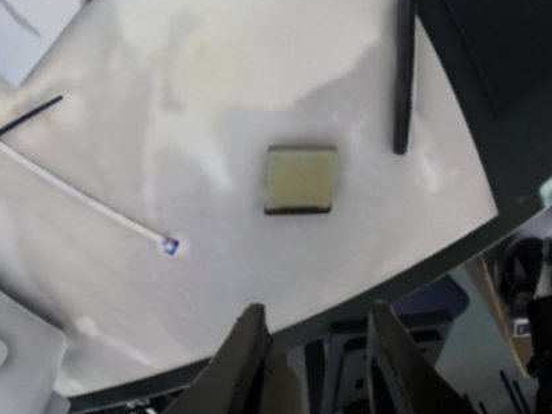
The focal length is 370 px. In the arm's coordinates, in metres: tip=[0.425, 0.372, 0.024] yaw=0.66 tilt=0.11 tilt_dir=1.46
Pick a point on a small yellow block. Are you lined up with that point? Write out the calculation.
Small yellow block: at (304, 188)
Going straight down, the gripper lands at: (300, 179)
Error right in the image ≈ 0.001 m
Error up in the image ≈ -0.005 m
Image right, in the arm's axes = (cos(yaw), sin(yaw)) = (cos(0.66), sin(0.66)) = (0.790, 0.613)
Image up, in the arm's axes = (-sin(yaw), cos(yaw)) = (-0.613, 0.790)
Move = error right × image right + error up × image up = 0.001 × (0.790, 0.613) + (-0.005) × (-0.613, 0.790) = (0.004, -0.003) m
Goal = tip + move = (0.425, 0.372) + (0.004, -0.003) = (0.429, 0.369) m
Length of the move = √(0.004² + (-0.003)²) = 0.005 m
Lined up (within 0.02 m)? 0.005 < 0.02, so yes
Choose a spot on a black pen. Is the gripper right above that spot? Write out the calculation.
Black pen: at (407, 111)
Going straight down, the gripper lands at: (300, 179)
Error right in the image ≈ 0.049 m
Error up in the image ≈ 0.032 m
Image right, in the arm's axes = (cos(yaw), sin(yaw)) = (cos(0.66), sin(0.66)) = (0.790, 0.613)
Image up, in the arm's axes = (-sin(yaw), cos(yaw)) = (-0.613, 0.790)
Move = error right × image right + error up × image up = 0.049 × (0.790, 0.613) + 0.032 × (-0.613, 0.790) = (0.019, 0.055) m
Goal = tip + move = (0.425, 0.372) + (0.019, 0.055) = (0.444, 0.427) m
Length of the move = √(0.019² + 0.055²) = 0.058 m
Lined up (within 0.02 m)? 0.058 ≥ 0.02, so no
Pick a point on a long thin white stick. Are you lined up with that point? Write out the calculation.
Long thin white stick: at (8, 150)
Going straight down, the gripper lands at: (300, 179)
Error right in the image ≈ -0.165 m
Error up in the image ≈ 0.021 m
Image right, in the arm's axes = (cos(yaw), sin(yaw)) = (cos(0.66), sin(0.66)) = (0.790, 0.613)
Image up, in the arm's axes = (-sin(yaw), cos(yaw)) = (-0.613, 0.790)
Move = error right × image right + error up × image up = -0.165 × (0.790, 0.613) + 0.021 × (-0.613, 0.790) = (-0.143, -0.085) m
Goal = tip + move = (0.425, 0.372) + (-0.143, -0.085) = (0.282, 0.287) m
Length of the move = √((-0.143)² + (-0.085)²) = 0.166 m
Lined up (within 0.02 m)? 0.166 ≥ 0.02, so no
